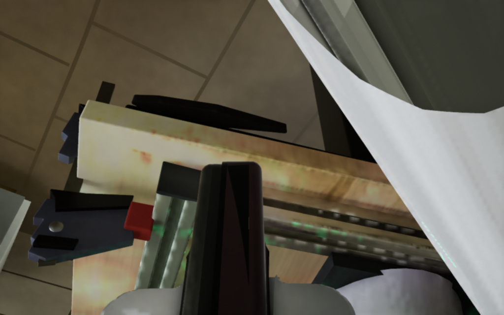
(1) Question for the scene: gripper goes 0.15 m ahead in its facing direction — is point (88, 235) still beyond it?
Solution: yes
(2) I need the distance from the fingertips to point (76, 221). I need it in m. Reply in plain English.
Solution: About 0.336 m from point (76, 221).
(3) How far to go forward till I'm level with point (386, 277)? I need it in m. Reply in plain English.
Solution: I'd say 0.208 m.
